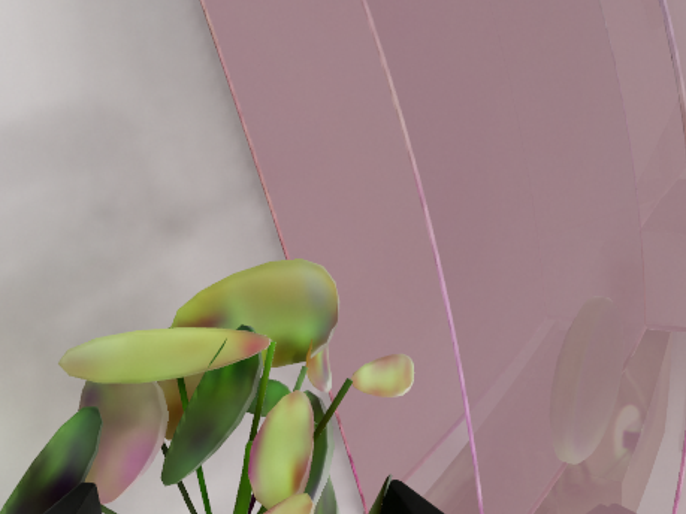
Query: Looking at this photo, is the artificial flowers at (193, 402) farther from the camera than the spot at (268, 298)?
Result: No.
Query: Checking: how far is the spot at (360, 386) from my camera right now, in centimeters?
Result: That's 11.1 centimeters.
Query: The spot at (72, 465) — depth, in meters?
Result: Roughly 0.090 meters from the viewpoint.
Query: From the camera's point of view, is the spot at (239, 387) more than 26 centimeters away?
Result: No.
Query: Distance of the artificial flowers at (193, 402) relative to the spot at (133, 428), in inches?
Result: I'd say 0.8 inches.
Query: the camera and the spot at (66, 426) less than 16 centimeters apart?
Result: Yes.
